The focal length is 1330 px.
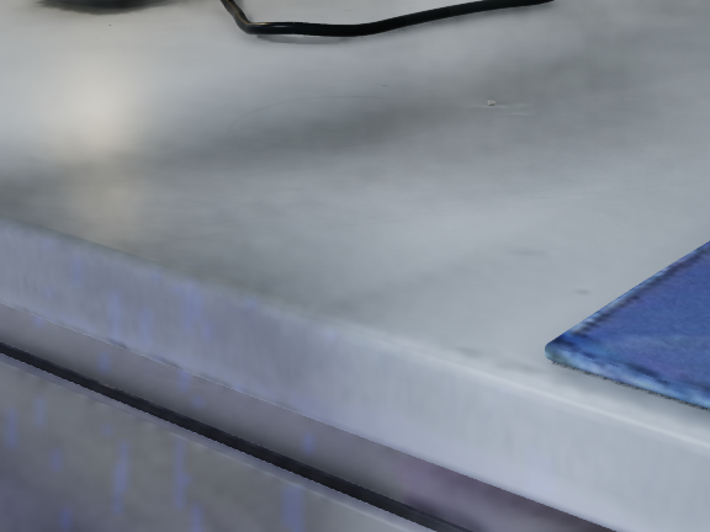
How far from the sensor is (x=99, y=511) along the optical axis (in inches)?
19.68

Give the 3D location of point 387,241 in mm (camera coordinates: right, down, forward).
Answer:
(11, -8, 443)

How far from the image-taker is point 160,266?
42.9 cm

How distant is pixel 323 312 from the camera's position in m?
0.390

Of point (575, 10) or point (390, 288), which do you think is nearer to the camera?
point (390, 288)

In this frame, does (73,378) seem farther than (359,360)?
Yes

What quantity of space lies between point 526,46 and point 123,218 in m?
0.321

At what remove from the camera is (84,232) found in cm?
46.0

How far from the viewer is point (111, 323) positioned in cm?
45.0

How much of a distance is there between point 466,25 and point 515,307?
0.417m

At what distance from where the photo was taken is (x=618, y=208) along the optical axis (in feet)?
1.538

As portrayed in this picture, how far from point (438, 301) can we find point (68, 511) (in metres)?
0.198

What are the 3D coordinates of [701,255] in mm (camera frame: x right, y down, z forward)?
(107, -3, 409)

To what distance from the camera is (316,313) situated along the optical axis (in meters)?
0.390

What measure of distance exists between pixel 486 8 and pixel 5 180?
0.382 meters

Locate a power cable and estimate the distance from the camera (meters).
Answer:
(364,28), 0.749 meters

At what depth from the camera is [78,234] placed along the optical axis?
45.8 cm

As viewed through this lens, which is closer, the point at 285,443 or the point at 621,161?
the point at 285,443
